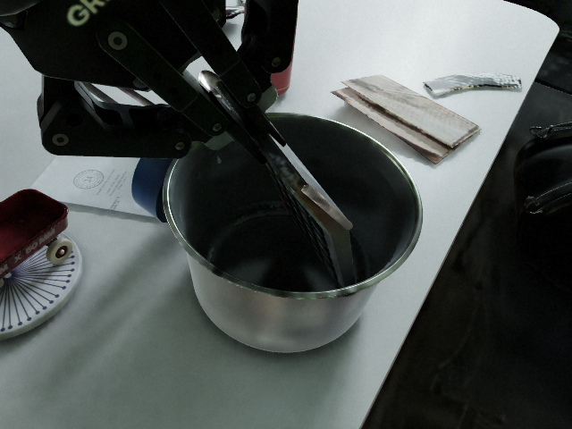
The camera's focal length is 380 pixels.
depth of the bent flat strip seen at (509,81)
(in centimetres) 61.9 cm
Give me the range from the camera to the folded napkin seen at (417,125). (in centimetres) 48.6 cm
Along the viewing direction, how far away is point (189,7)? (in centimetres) 13.2 cm
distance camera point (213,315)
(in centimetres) 27.9 cm
